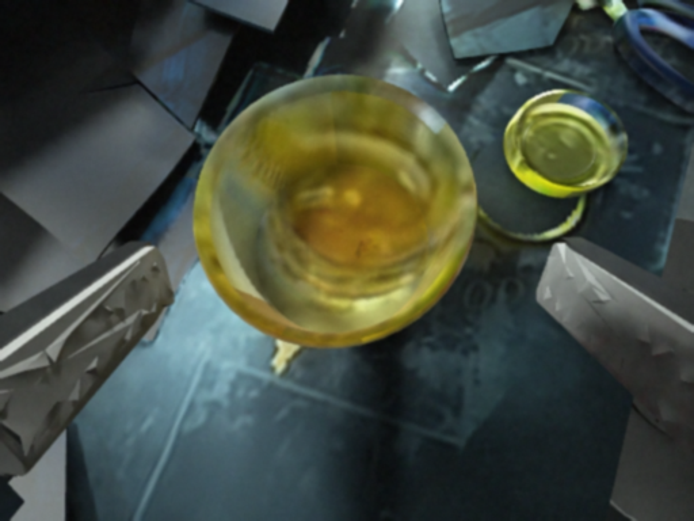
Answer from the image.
- Between the open yellow jar at (335,219) and the yellow jar lid at (593,144), which is further from where the shot was taken? Answer in JSON.
- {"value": "yellow jar lid"}
- Is point (610,37) in excess of 43 cm from the lens? Answer in JSON.
- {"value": false}
- What's the camera's distance to point (100,156)? (Unit: cm) Answer in JSON.
- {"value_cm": 14.2}
- distance from camera to point (288,307)? (Unit: cm) Answer in JSON.
- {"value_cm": 9.2}
